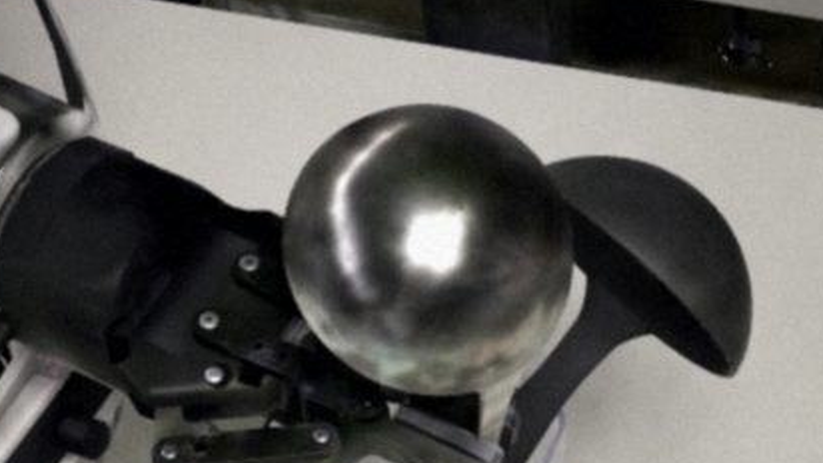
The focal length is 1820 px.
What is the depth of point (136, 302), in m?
0.593
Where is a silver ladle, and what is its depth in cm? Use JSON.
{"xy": [440, 322], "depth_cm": 51.5}
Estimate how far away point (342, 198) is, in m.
0.520
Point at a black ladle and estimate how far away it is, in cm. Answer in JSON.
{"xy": [632, 276], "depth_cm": 64.9}
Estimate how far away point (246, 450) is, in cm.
57.0
